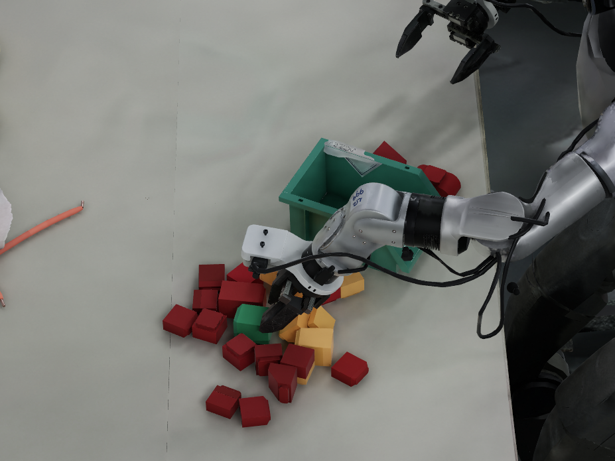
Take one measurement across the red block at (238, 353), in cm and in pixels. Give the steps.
Real size ≈ 3.6 cm
Edges: (230, 363), (250, 339)
Size in the image = sqrt((250 - 230)^2 + (363 - 339)^2) = 31 px
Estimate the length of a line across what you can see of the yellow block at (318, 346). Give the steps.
Real size ≈ 3.9 cm
Edges: (300, 345), (332, 347)
Size in the image = sqrt((332 - 300)^2 + (347 - 345)^2) = 32 px
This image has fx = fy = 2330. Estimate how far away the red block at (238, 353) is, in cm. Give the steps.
Depth = focal length * real size / size in the image = 2330 * 3.6 / 31 = 270.6 cm
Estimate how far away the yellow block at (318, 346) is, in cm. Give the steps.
Depth = focal length * real size / size in the image = 2330 * 3.9 / 32 = 284.0 cm
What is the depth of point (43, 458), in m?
2.643
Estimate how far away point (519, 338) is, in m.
3.150
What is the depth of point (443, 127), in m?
3.015
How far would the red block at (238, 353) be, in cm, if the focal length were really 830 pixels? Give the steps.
Depth = focal length * real size / size in the image = 830 * 3.6 / 31 = 96.4 cm
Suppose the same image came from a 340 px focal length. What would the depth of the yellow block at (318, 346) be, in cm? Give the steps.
Depth = focal length * real size / size in the image = 340 * 3.9 / 32 = 41.4 cm
